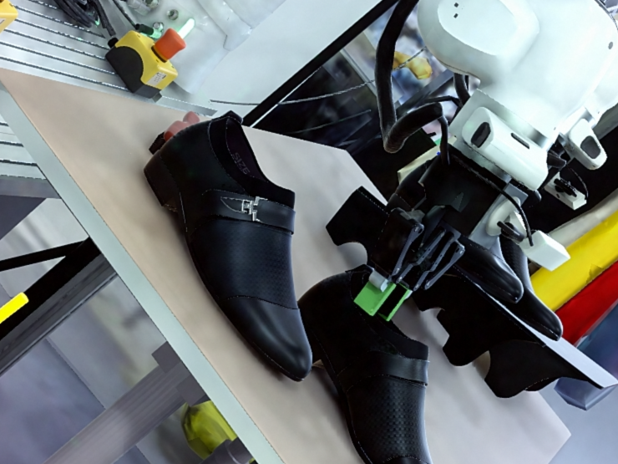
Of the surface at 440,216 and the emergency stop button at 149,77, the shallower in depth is the surface at 440,216.
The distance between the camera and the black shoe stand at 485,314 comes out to 1.89 meters.
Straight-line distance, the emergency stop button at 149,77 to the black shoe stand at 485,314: 0.60 meters.
